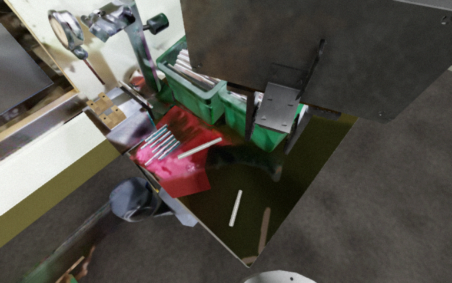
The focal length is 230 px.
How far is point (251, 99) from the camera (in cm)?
21.8
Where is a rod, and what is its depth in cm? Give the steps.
Position in the image: (233, 216)
Edge pixels: (230, 226), (240, 190)
Size in the image = √((240 - 230)² + (226 - 190)²) = 37 px
True size ≈ 8.4 cm
Depth = focal length · true size / size in the image = 230 · 8.4 / 37 = 52.2 cm
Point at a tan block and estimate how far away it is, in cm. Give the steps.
Position in the image: (104, 99)
Edge pixels: (91, 109), (108, 97)
Size in the image = √((108 - 91)² + (109 - 97)²) = 21 px
True size ≈ 4.6 cm
Depth = focal length · true size / size in the image = 230 · 4.6 / 21 = 50.4 cm
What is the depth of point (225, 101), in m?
0.518
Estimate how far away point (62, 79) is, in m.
0.783
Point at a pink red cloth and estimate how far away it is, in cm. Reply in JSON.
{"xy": [179, 176], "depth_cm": 56.1}
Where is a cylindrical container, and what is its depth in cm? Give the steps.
Position in the image: (141, 199)
Edge pixels: (117, 184), (149, 216)
Size in the image = √((149 - 117)² + (216 - 184)²) = 45 px
True size ≈ 24.1 cm
Depth = focal length · true size / size in the image = 230 · 24.1 / 45 = 123.2 cm
